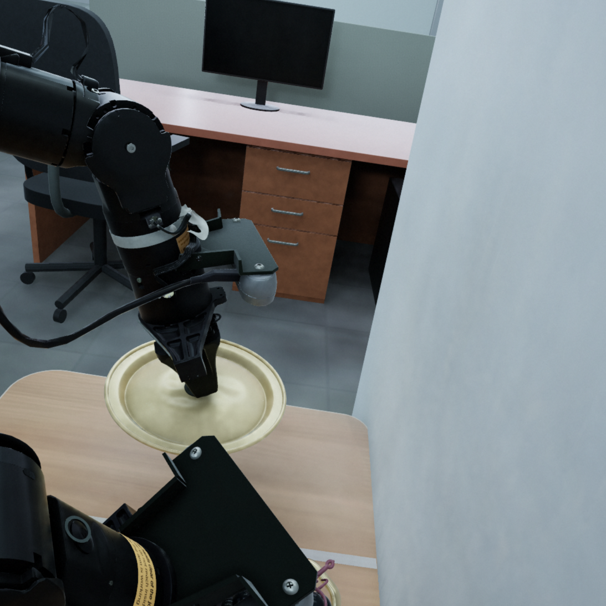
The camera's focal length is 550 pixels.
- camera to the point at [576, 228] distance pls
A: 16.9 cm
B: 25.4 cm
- B
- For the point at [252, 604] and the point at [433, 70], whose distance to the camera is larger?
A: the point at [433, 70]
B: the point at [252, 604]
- A
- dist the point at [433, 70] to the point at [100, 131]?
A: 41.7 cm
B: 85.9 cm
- A
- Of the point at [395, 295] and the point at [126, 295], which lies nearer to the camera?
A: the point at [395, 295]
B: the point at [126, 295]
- A
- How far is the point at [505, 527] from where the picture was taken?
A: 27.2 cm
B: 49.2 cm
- A
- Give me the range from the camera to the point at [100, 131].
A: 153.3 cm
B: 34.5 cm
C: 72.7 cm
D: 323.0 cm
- B
